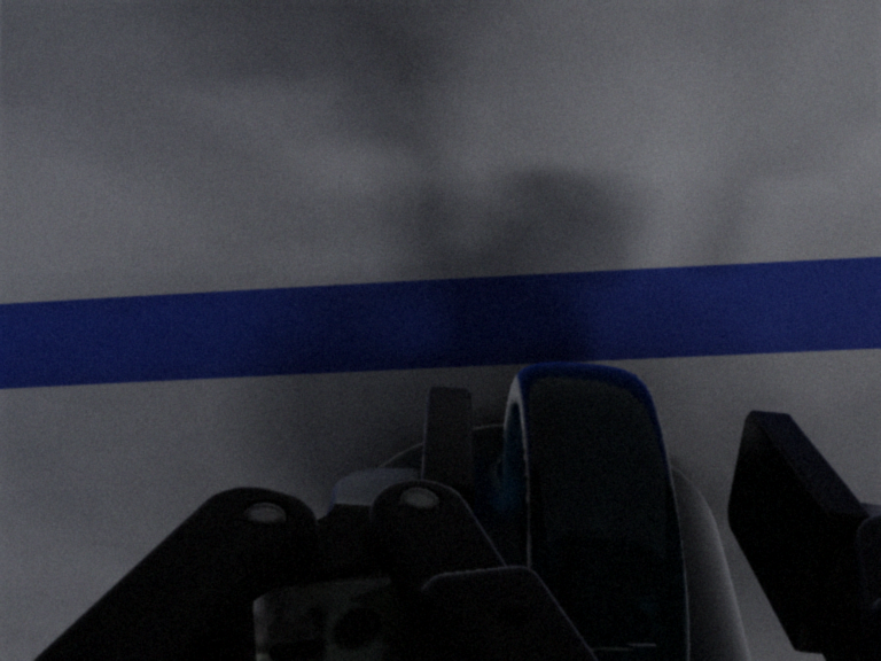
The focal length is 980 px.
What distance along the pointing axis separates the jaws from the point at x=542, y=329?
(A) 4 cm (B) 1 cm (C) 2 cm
(A)

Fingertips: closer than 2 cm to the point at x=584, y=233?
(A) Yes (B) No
(B)

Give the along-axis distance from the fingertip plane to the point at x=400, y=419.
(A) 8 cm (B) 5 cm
(B)

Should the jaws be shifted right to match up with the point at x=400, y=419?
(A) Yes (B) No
(B)

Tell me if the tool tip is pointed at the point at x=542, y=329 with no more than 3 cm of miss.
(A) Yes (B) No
(A)

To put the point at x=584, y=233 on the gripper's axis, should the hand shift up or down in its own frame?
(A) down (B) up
(B)

